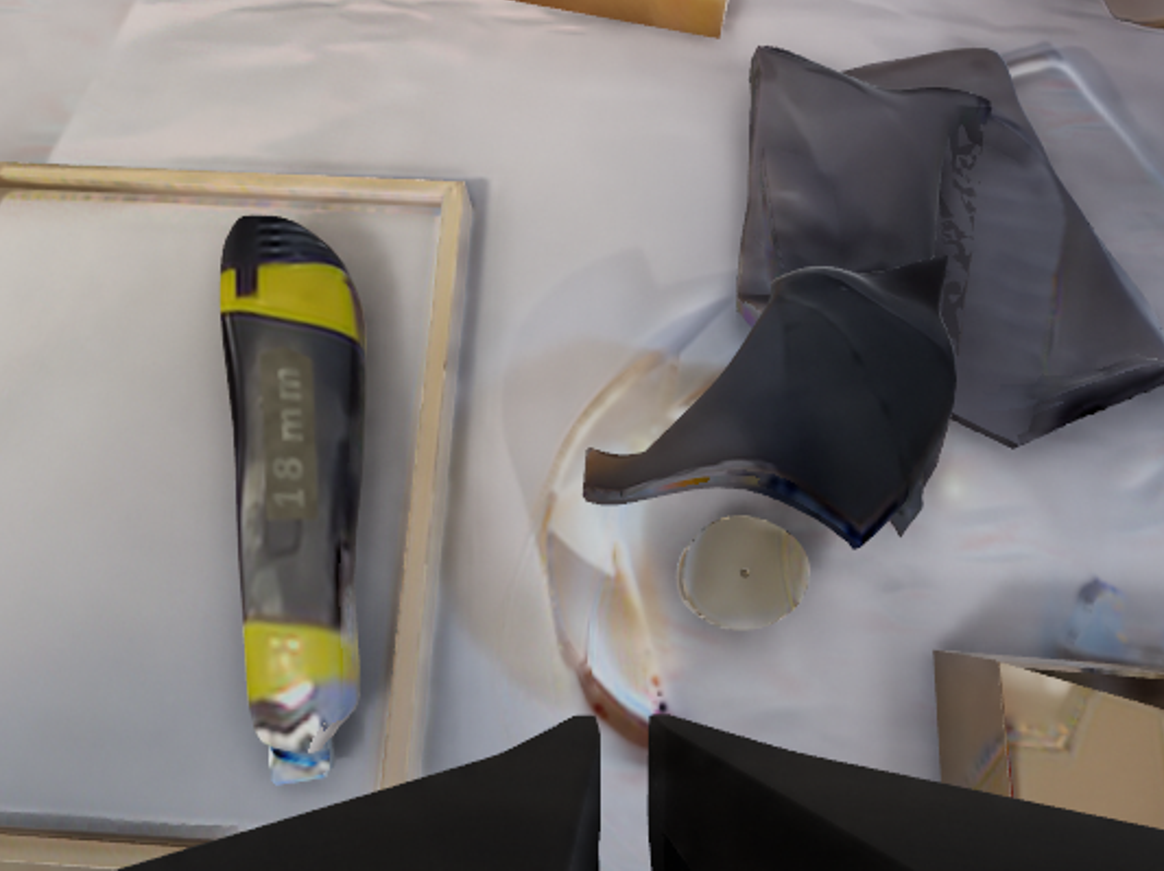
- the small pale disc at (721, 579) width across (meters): 0.034
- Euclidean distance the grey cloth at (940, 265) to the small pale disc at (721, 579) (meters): 0.111
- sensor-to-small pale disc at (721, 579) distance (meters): 0.192
